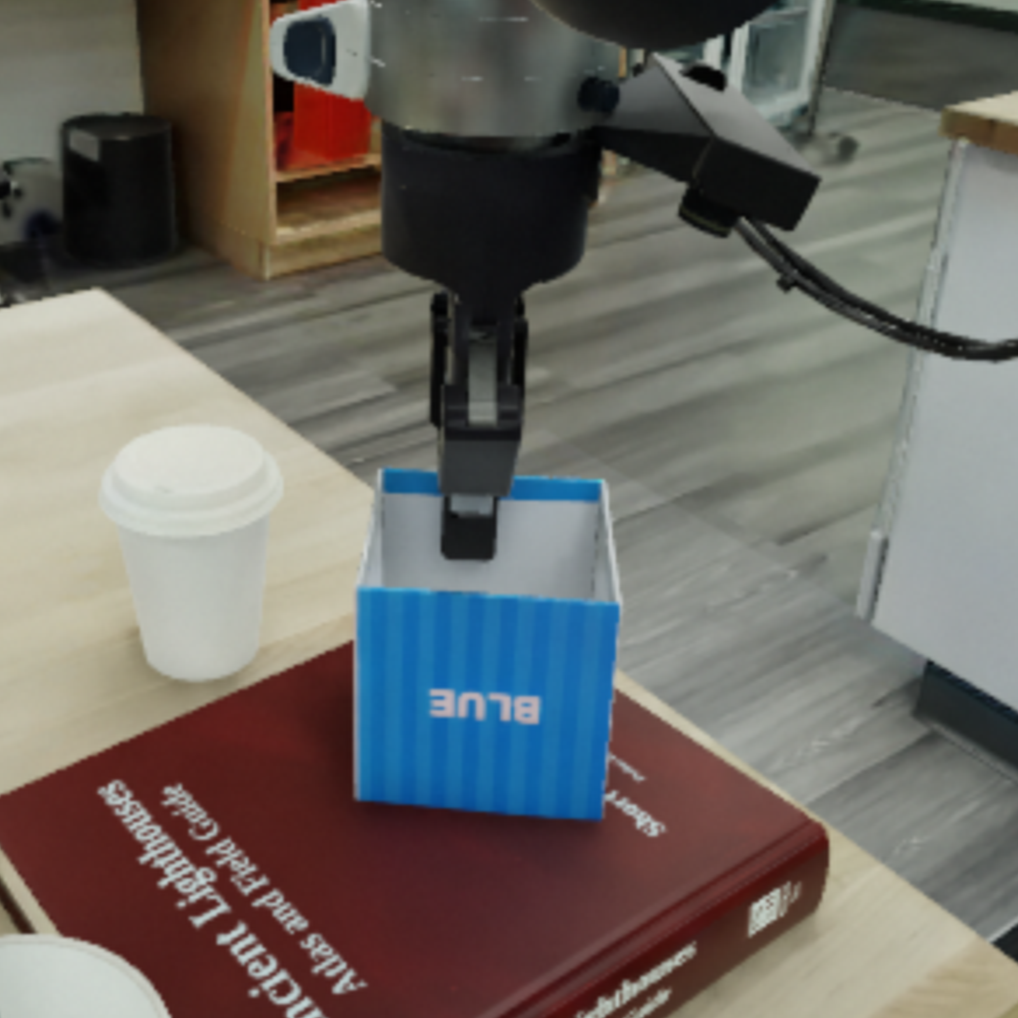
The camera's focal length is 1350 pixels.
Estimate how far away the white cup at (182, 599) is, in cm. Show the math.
Physical span ≈ 5.9 cm
Edges: (133, 603), (262, 594)
Span in pixels = √((262 - 133)² + (603 - 594)²) = 129 px
Depth = focal length × physical span / span in pixels = 1350 × 5.9 / 129 = 61.7 cm
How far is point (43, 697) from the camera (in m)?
0.615
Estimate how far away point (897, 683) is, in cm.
202.3
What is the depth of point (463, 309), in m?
0.466
